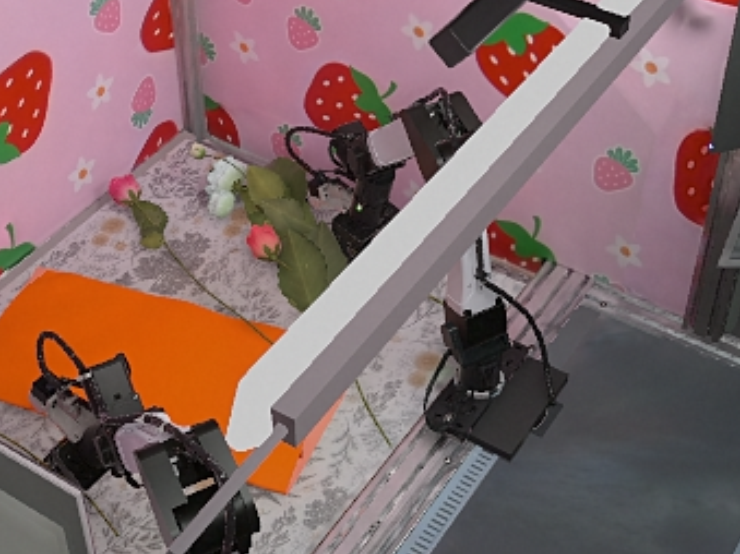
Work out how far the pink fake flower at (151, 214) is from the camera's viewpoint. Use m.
2.32 m
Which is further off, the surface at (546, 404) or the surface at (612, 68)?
The surface at (546, 404)
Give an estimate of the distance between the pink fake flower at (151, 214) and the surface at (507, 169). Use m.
1.38 m
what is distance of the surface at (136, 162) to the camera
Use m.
2.48 m
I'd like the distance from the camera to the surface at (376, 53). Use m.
2.20 m
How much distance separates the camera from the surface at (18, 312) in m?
2.18 m
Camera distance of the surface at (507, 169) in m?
1.02 m
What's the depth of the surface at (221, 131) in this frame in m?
2.55 m
